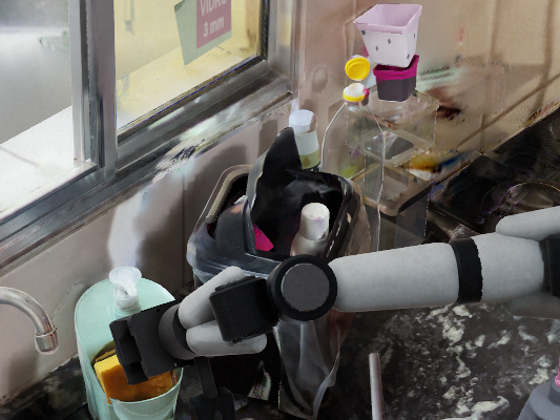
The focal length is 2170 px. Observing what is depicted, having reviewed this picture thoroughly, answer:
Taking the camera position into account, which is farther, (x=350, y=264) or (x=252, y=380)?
(x=252, y=380)

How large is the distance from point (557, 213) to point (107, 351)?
53.3 cm

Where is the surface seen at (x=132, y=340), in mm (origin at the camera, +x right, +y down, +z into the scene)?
(-148, 132, 2189)

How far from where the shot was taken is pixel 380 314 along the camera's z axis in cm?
259.3

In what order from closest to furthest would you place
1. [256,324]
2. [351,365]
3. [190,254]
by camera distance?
[256,324]
[190,254]
[351,365]

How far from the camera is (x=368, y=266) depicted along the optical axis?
6.827 feet

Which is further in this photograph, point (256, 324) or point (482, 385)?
point (482, 385)

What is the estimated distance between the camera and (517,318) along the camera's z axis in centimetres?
259.4

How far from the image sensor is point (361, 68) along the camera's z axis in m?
2.502

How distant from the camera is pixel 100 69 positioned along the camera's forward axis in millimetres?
2271

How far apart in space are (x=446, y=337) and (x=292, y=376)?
248 millimetres

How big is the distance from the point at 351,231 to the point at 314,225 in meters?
0.041

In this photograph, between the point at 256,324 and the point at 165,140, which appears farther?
the point at 165,140

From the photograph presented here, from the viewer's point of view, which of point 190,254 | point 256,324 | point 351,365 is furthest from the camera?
point 351,365

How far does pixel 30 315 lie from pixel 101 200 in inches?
13.23

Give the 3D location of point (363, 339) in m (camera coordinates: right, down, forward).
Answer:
(0.098, 0.152, 2.555)

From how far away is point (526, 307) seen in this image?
2.108 m

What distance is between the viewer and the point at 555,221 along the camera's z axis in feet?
6.855

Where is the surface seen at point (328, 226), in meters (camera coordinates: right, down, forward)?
(0.054, 0.018, 2.410)

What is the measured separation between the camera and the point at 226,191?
96.13 inches

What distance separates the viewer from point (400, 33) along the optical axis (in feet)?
8.261

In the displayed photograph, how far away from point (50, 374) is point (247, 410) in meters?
0.225

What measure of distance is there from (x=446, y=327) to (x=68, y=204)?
50.7 cm
